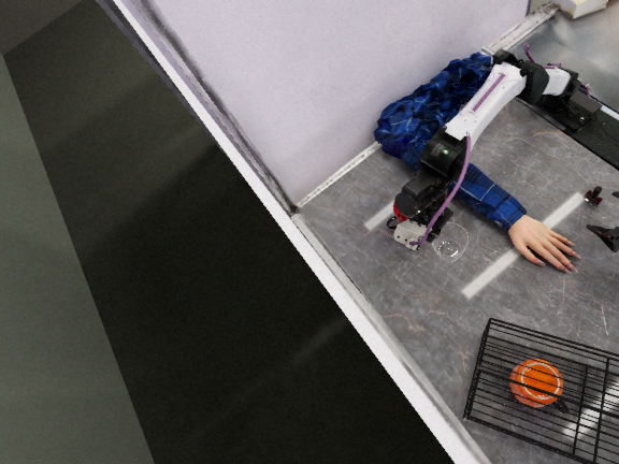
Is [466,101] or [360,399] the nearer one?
[466,101]

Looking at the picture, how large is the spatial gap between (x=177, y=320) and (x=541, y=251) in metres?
1.720

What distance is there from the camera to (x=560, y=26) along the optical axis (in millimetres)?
1209

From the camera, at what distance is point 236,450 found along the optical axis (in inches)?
68.38

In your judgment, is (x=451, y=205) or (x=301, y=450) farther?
(x=301, y=450)

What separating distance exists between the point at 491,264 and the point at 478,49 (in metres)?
0.728

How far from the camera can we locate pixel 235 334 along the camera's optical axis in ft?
6.434

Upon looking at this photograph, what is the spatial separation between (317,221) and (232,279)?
1.031 m

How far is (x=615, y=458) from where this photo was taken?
0.758 m

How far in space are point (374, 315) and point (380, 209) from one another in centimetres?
29.8

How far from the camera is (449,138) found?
768mm

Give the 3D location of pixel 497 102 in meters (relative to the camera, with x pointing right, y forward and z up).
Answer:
(0.361, 0.760, 0.248)

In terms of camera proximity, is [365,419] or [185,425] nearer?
[365,419]

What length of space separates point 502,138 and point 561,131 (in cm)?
15.1

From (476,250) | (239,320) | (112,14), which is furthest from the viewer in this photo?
(239,320)

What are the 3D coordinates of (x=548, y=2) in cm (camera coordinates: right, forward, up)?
(77.0, 126.4, 73.8)

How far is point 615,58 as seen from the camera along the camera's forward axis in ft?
3.632

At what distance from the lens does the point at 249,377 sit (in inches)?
72.90

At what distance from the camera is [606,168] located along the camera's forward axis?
99.2 cm

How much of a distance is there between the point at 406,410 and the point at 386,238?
2.850 ft

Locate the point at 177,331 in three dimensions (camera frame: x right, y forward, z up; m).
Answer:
(-0.648, 2.066, -0.494)

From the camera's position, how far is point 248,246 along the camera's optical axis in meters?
2.148

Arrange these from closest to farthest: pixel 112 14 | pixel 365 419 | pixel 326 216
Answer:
1. pixel 112 14
2. pixel 326 216
3. pixel 365 419
